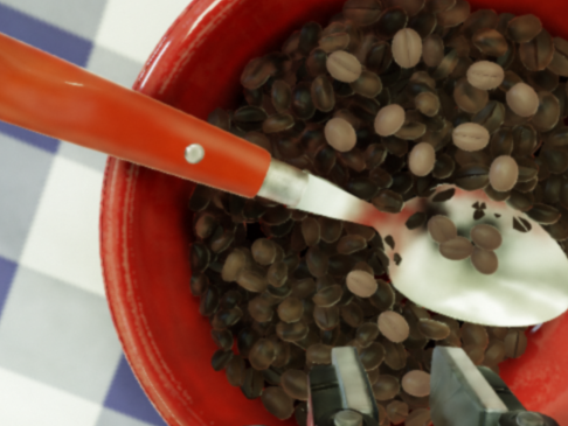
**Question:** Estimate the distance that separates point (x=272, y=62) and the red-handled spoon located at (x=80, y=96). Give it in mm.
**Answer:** About 61 mm.

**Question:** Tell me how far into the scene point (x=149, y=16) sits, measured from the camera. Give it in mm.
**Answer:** About 200 mm.

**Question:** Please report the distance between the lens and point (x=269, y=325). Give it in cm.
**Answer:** About 19 cm.

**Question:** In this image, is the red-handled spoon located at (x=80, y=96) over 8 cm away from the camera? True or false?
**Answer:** True.

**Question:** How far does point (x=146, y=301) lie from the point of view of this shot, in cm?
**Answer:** About 16 cm.

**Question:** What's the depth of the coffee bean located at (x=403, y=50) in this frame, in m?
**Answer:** About 0.17 m.

